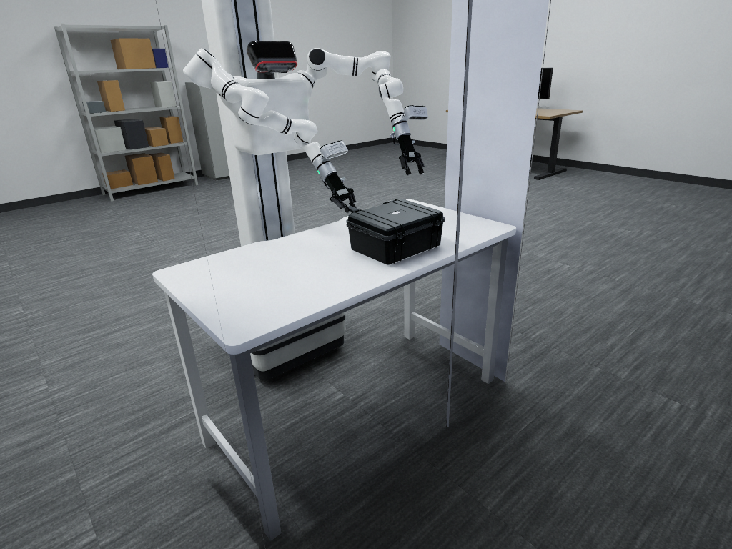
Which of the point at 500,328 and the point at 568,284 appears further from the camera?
the point at 568,284

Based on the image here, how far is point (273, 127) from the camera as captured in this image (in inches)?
61.20

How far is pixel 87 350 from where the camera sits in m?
2.42

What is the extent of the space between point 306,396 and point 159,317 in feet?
4.03

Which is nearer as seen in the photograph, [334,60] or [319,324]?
[334,60]

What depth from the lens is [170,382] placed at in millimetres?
2141

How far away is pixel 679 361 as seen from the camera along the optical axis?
2149 millimetres

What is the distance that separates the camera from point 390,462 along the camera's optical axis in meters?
1.67

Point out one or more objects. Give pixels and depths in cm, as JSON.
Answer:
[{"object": "black box", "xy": [379, 225], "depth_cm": 142.3}]

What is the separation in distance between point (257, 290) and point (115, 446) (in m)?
1.03

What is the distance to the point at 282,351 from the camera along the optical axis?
2062 mm

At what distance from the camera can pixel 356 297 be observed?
128.4cm

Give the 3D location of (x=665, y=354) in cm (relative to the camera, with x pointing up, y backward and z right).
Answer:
(-39.0, -219.9, 145.6)

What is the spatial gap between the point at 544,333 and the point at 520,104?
4.201 ft

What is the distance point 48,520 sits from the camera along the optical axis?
1.50 metres

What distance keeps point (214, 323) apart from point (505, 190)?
1.19 meters

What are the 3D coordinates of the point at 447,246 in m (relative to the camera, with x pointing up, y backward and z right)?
(0.097, -1.591, 0.285)

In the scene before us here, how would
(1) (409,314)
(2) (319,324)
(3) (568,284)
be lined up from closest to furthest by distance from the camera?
1. (2) (319,324)
2. (1) (409,314)
3. (3) (568,284)
